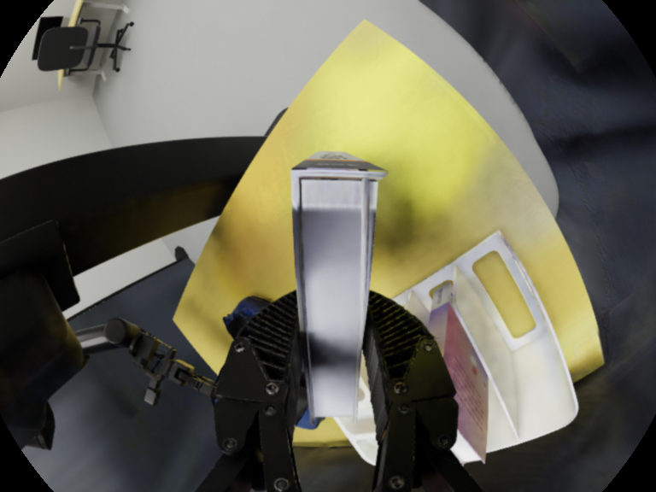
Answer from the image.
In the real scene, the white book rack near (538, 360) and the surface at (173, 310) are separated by 1975 mm, point to point.
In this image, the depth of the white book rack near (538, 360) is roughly 280 mm.
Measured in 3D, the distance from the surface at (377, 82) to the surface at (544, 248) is 349 mm.
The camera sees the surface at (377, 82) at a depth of 313 mm.
